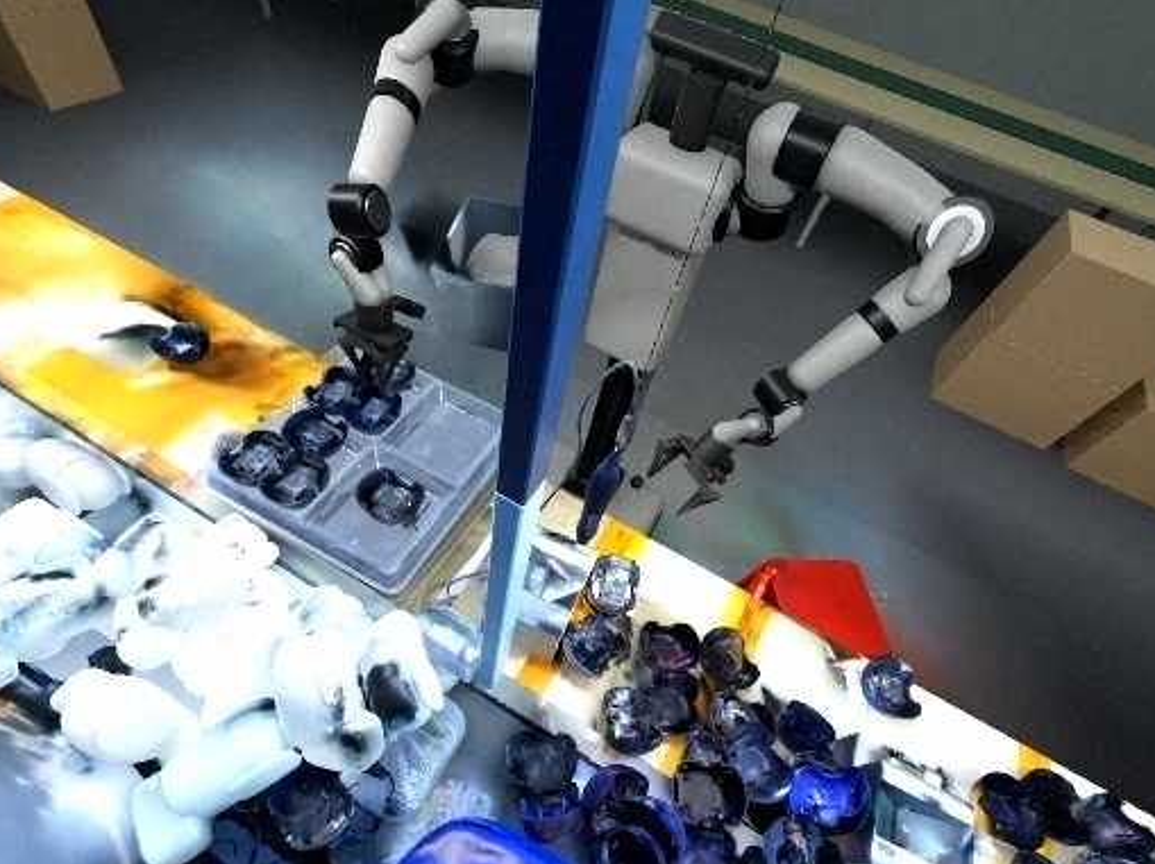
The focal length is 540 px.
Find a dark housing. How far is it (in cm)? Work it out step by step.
Position in the image: (634, 731)
Edge pixels: (615, 687), (638, 757)
Apparent size = √((638 − 615)² + (757 − 687)²) = 74 px
Physical size ≈ 10.6 cm
Distance = focal length × physical size / apparent size = 540 × 10.6 / 74 = 77.4 cm
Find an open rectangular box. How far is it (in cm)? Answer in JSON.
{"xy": [920, 819], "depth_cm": 73.3}
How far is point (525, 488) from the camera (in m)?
0.39
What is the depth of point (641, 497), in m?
1.80
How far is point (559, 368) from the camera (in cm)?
31.3
